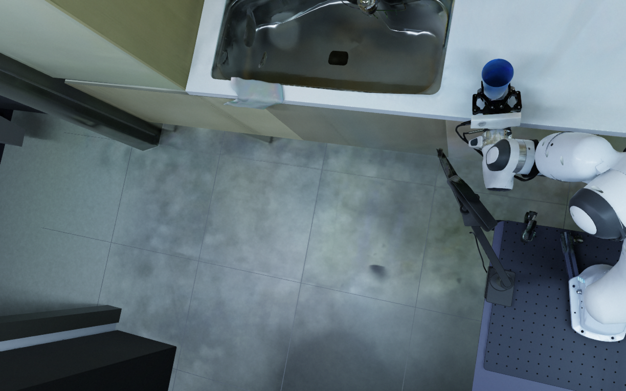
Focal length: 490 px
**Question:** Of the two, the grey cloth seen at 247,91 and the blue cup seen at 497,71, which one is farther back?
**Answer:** grey cloth

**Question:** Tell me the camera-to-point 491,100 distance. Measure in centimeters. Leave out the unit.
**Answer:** 148

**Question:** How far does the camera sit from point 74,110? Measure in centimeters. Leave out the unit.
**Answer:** 227

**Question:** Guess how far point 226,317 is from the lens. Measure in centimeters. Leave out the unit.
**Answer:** 262

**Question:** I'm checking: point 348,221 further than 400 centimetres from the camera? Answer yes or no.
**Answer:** no

